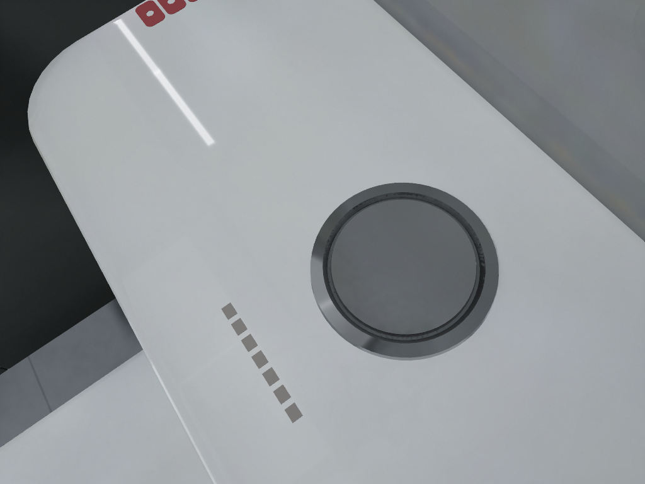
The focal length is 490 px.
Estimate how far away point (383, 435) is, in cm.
15.3
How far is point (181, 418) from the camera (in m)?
0.17
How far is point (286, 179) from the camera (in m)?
0.19
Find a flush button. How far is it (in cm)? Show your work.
Location: (405, 257)
Endpoints: (330, 268), (476, 268)
Span in the image = 476 − 330 = 146 px
Real span ≈ 5.0 cm
Depth = focal length × real span / span in the image = 490 × 5.0 / 146 = 16.8 cm
